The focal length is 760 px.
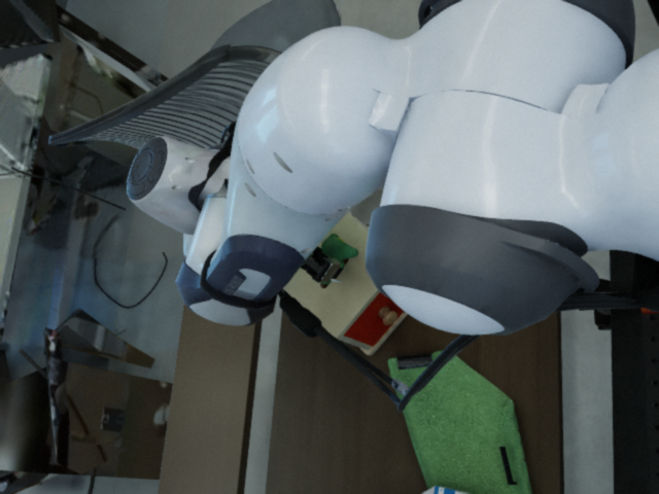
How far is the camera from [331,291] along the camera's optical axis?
3.489 ft

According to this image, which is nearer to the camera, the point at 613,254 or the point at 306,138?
the point at 306,138

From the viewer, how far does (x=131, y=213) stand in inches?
102.10

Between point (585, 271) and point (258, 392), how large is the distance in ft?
5.90

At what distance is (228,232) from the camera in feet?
1.91

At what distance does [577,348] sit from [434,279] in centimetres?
141.1

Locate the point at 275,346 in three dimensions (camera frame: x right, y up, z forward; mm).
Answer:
(-149, -274, 2109)

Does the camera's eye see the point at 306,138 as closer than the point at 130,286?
Yes

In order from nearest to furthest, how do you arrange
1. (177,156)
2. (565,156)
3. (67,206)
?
(565,156)
(177,156)
(67,206)

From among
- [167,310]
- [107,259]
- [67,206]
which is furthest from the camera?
[67,206]

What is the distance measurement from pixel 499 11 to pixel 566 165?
93mm

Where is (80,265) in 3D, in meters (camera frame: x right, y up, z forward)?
(-0.864, -0.063, 2.654)

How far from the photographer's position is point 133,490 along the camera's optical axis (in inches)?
87.60

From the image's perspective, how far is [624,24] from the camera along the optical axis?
1.315 ft

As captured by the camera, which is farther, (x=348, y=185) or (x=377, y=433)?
(x=377, y=433)

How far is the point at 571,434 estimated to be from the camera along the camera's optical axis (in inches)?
64.06

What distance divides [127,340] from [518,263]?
2.21 meters

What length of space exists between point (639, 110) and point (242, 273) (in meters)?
0.36

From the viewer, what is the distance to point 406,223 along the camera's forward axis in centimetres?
37.7

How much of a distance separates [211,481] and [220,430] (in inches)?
2.71

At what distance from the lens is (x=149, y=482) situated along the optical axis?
2.20 meters

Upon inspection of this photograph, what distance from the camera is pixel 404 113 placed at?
41.8cm

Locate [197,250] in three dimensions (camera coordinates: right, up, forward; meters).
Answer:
(-0.127, -0.003, 0.735)
